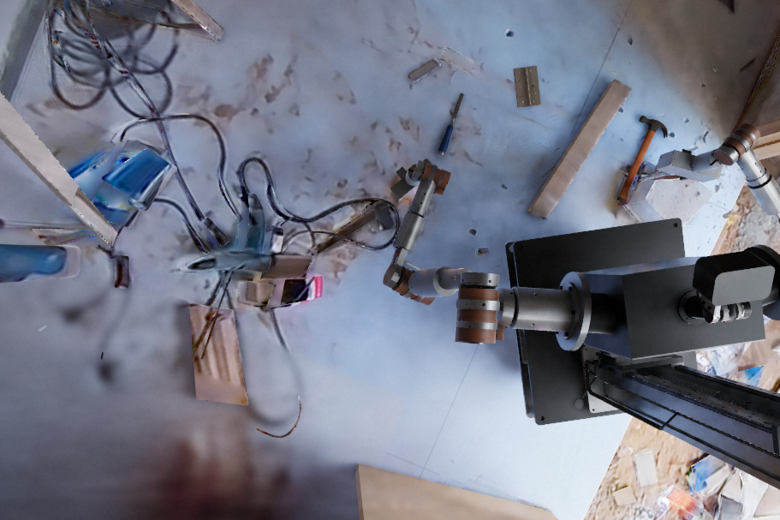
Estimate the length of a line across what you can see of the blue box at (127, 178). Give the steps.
Real size ~ 17.8 cm
Edge pixels: (112, 166), (154, 198)
Apparent size = sqrt((154 - 112)**2 + (198 - 166)**2) = 53 px
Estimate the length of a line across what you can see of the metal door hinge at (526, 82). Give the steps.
Real size ~ 12.3 cm
Edge pixels: (524, 66), (529, 105)
Apparent size = sqrt((529 - 524)**2 + (105 - 66)**2) = 39 px
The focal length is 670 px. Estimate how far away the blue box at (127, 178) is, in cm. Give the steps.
Depth = focal length * real size / apparent size = 670 * 17.8 / 53 = 225.0 cm
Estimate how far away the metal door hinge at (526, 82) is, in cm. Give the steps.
Depth = focal length * real size / apparent size = 670 * 12.3 / 39 = 211.3 cm
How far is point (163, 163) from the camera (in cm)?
207.3
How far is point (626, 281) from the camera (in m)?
1.40
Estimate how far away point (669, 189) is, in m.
2.08
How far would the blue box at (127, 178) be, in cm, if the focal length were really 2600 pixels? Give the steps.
Depth = focal length * real size / apparent size = 2600 * 17.8 / 53 = 873.2 cm
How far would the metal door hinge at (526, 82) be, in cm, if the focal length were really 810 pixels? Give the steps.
Depth = focal length * real size / apparent size = 810 * 12.3 / 39 = 255.5 cm
